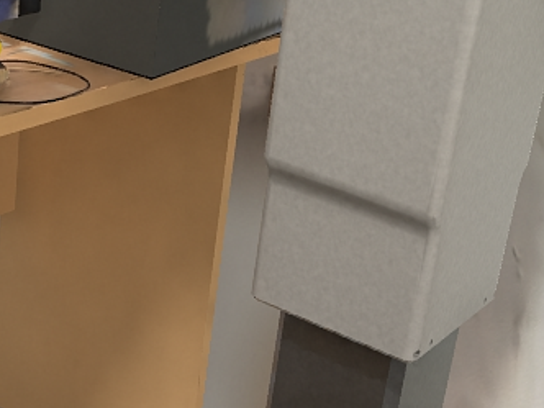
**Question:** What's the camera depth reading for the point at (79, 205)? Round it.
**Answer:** approximately 1.8 m

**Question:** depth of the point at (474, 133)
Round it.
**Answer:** approximately 0.9 m

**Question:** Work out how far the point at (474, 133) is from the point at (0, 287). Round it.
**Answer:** approximately 1.1 m

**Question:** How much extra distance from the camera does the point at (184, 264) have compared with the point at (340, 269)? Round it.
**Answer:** approximately 0.7 m

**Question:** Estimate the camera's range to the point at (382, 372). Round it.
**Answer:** approximately 1.0 m

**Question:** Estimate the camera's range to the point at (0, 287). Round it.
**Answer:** approximately 1.9 m

